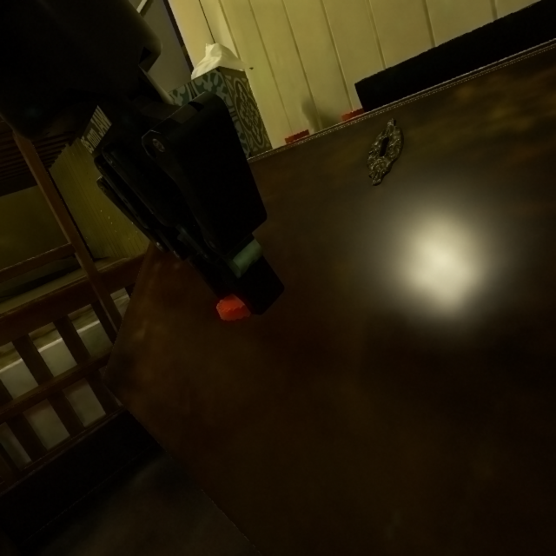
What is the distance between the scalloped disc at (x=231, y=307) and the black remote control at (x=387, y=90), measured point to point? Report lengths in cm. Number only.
27.1
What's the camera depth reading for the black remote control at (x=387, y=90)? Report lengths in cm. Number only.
36.4
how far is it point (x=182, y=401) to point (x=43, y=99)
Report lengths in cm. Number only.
32.6
